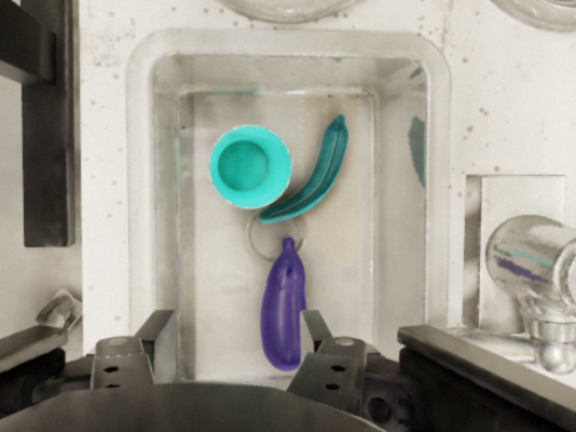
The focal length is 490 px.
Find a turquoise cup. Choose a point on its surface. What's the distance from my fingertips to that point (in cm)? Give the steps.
Where the fingertips would meet: at (238, 332), depth ≈ 17.1 cm
Turquoise cup: at (249, 166), depth ≈ 34.1 cm
Forward = object depth − fingertip depth = 34.1 − 17.1 = 17.0 cm
Right of the fingertips ≈ 0.1 cm
Down from the fingertips ≈ -6.4 cm
Total distance = √(forward² + right² + down²) = √(17.0² + 0.1² + (-6.4)²) = 18.2 cm
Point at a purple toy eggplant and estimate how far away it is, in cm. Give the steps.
Pixel: (283, 345)
Opposite edges: (276, 368), (292, 238)
Span in the image = √((292 − 276)² + (368 − 238)²) = 131 px
Real span ≈ 8.7 cm
Distance from the camera = focal length × real span / span in the image = 490 × 8.7 / 131 = 32.5 cm
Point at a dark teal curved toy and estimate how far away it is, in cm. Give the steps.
Pixel: (340, 138)
Opposite edges: (278, 222), (348, 132)
Span in the image = √((348 − 278)² + (222 − 132)²) = 114 px
Real span ≈ 7.8 cm
Distance from the camera = focal length × real span / span in the image = 490 × 7.8 / 114 = 33.5 cm
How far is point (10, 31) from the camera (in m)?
0.579
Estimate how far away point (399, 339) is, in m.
0.121
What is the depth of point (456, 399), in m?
0.098
